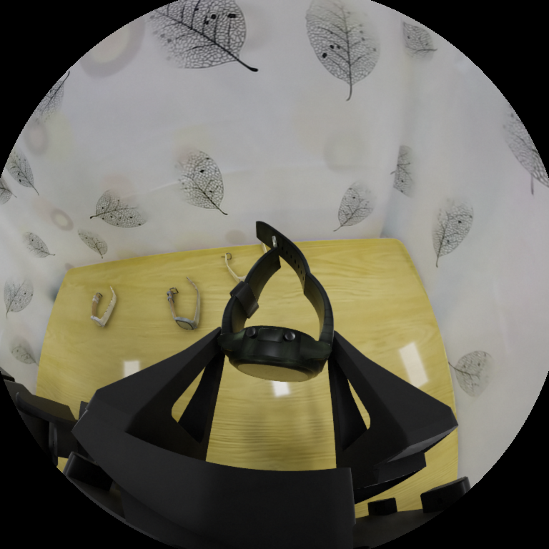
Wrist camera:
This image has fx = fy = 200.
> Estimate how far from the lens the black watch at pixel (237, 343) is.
Its depth is about 8.7cm.
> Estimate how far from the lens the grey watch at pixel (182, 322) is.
Its depth is about 28.9cm.
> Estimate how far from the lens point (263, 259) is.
Its depth is about 13.4cm.
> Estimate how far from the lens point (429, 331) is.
Its depth is about 28.6cm.
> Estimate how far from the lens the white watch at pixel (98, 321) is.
Its depth is about 29.1cm.
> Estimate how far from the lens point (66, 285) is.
Its depth is about 37.4cm.
